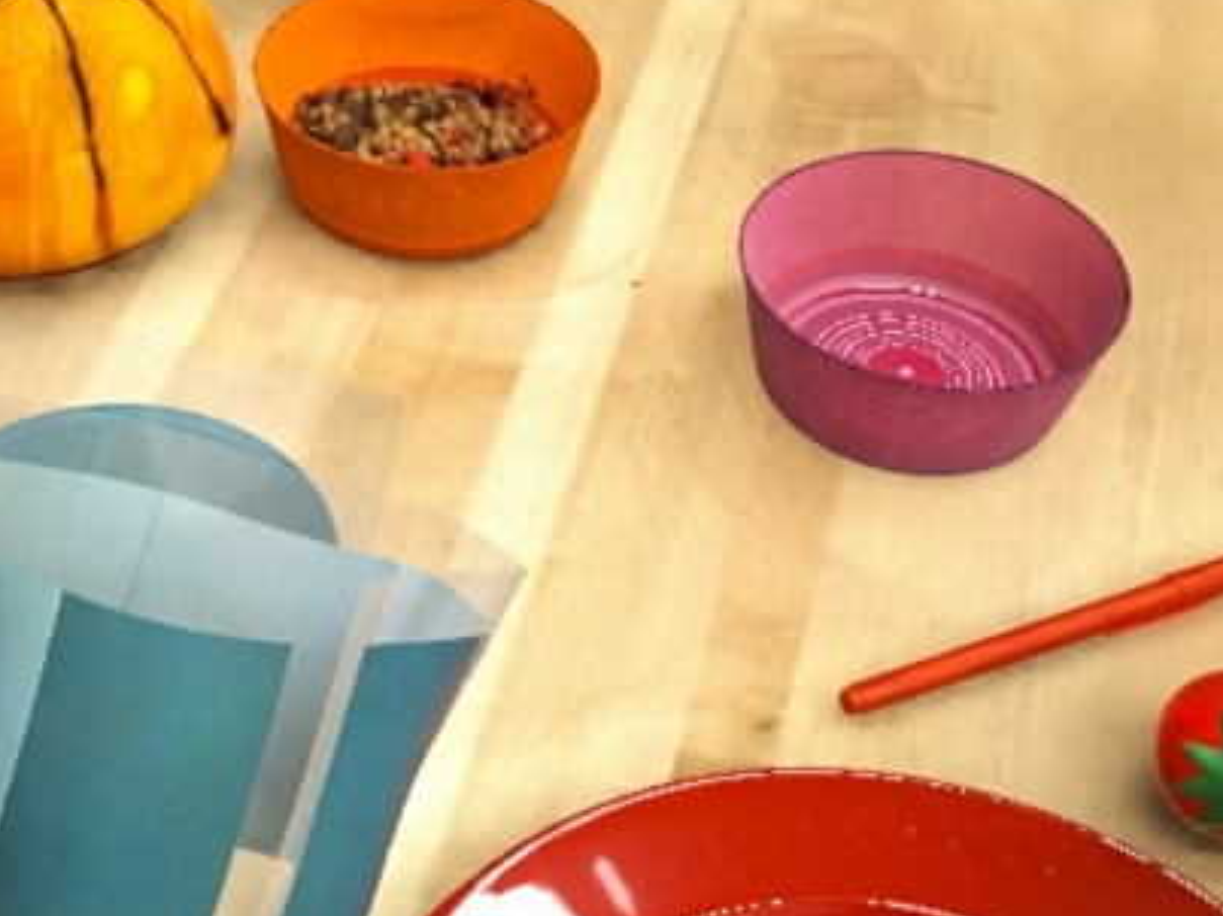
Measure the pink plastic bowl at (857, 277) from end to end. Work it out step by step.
Actual span ≈ 11.8 cm
Opposite edges: (746, 312), (1128, 312)
Apparent span = 1128 - 746 = 382 px
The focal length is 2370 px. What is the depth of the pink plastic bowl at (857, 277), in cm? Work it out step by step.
Depth = focal length × actual span / apparent span = 2370 × 11.8 / 382 = 73.2 cm
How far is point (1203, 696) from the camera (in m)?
0.61
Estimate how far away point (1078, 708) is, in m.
0.66
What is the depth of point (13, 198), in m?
0.74
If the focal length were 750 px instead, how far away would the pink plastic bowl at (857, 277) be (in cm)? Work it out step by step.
Depth = focal length × actual span / apparent span = 750 × 11.8 / 382 = 23.2 cm
